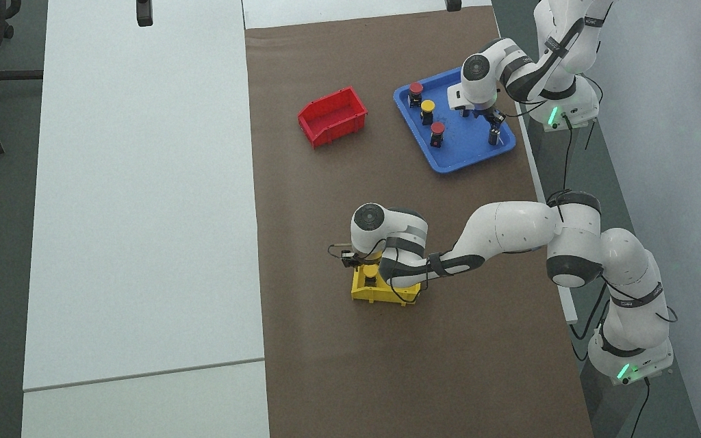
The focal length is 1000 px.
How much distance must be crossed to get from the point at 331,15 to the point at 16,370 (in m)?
1.598

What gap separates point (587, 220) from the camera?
7.084 ft

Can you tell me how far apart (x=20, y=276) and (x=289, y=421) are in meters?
1.527

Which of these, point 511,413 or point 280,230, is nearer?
point 511,413

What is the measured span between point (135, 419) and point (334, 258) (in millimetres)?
674

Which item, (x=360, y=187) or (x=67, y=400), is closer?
(x=67, y=400)

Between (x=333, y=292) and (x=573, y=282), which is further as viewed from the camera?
(x=333, y=292)

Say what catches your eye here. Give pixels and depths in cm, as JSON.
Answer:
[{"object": "red bin", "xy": [321, 124], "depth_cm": 296.2}]

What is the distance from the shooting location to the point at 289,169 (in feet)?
9.480

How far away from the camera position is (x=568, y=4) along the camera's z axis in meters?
2.484

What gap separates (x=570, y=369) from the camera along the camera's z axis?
2554 millimetres

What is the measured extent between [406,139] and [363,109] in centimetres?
15.7

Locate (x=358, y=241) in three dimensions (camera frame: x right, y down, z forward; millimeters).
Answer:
(18, 54, 2343)

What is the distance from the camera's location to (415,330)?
261.9cm

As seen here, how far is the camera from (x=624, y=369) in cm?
259.6

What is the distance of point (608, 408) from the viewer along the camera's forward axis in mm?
2876

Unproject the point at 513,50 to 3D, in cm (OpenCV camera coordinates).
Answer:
(41.7, -43.3, 256.1)

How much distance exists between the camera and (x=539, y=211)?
2130 millimetres
